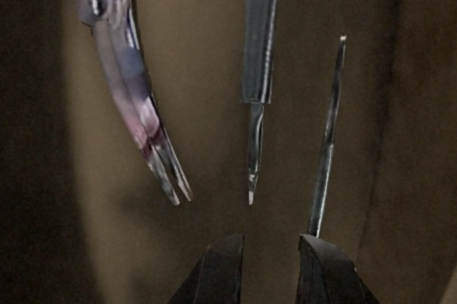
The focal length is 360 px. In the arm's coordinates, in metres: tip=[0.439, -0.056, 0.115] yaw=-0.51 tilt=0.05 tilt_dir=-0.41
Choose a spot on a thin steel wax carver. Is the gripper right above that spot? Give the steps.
Thin steel wax carver: at (316, 231)
Spot straight below the gripper: (271, 187)
Error right in the image ≈ 0.018 m
Error up in the image ≈ -0.014 m
Image right, in the arm's axes = (cos(yaw), sin(yaw)) = (cos(-0.51), sin(-0.51)) = (0.873, -0.488)
Image up, in the arm's axes = (-sin(yaw), cos(yaw)) = (0.488, 0.873)
Move = error right × image right + error up × image up = 0.018 × (0.873, -0.488) + (-0.014) × (0.488, 0.873) = (0.009, -0.021) m
Target = tip + move = (0.439, -0.056) + (0.009, -0.021) = (0.448, -0.077) m
Length of the move = √(0.009² + (-0.021)²) = 0.023 m
Lined up (within 0.02 m)? 0.023 ≥ 0.02, so no
